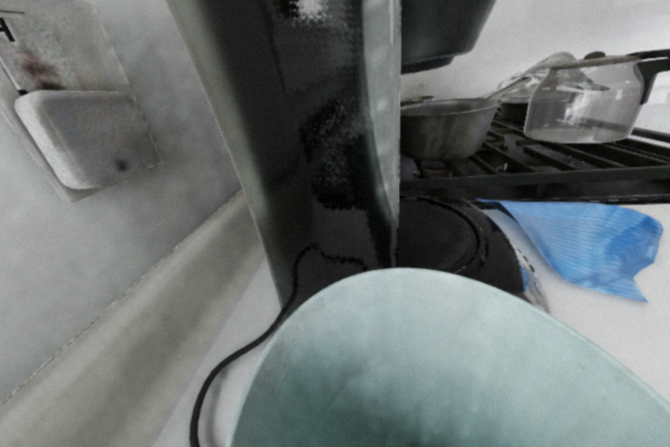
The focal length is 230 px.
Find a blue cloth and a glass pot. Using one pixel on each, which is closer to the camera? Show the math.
Blue cloth: at (598, 243), depth: about 25.0 cm
Glass pot: at (593, 82), depth: about 37.9 cm
Compare the depths: 25.0 < 37.9
Closer: blue cloth
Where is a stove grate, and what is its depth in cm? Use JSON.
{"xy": [609, 173], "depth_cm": 32.0}
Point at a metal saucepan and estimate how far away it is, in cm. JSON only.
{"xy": [444, 133], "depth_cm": 39.4}
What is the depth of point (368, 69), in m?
0.112
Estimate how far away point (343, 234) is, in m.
0.163
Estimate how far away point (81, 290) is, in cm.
16.2
